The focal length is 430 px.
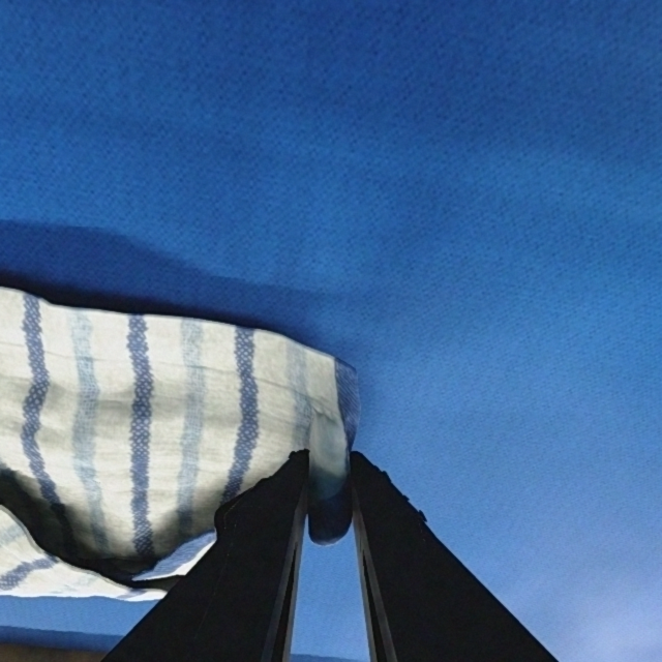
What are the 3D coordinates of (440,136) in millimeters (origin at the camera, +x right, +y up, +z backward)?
(25, 44, -98)

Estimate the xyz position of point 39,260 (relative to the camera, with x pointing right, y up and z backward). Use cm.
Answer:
(-8.0, 1.9, -11.8)

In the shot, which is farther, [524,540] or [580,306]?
[524,540]

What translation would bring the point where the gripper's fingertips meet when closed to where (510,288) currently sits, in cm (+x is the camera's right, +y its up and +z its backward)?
(4.9, 4.9, -0.4)

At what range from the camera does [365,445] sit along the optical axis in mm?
150

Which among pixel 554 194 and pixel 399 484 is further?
pixel 399 484

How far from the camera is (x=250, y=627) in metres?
0.06

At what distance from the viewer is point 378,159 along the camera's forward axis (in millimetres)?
101

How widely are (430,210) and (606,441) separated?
103mm

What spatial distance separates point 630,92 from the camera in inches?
3.62

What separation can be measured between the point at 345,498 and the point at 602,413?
93 mm

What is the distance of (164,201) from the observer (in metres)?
0.11

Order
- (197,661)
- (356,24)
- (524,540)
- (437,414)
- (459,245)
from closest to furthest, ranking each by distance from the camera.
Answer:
(197,661) → (356,24) → (459,245) → (437,414) → (524,540)

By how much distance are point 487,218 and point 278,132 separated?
2.15 inches

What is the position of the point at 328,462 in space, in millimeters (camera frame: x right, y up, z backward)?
(-1, -32, -103)

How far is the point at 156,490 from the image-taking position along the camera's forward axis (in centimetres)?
13.7

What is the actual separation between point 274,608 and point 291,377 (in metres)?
0.06

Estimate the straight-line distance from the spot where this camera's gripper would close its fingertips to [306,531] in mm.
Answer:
78

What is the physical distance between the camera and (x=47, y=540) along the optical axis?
0.15m

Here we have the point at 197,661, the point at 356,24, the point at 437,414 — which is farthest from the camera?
the point at 437,414

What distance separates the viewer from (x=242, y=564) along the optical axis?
0.240 feet

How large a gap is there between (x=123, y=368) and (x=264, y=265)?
47mm

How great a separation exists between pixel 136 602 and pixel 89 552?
0.270ft

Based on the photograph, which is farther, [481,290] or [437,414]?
[437,414]

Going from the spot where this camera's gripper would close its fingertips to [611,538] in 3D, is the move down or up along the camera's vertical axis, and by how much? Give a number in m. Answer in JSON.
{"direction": "down", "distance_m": 0.045}

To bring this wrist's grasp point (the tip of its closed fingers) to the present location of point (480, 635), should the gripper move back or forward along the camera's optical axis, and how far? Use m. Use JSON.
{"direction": "back", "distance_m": 0.053}

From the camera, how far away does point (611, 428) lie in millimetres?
142
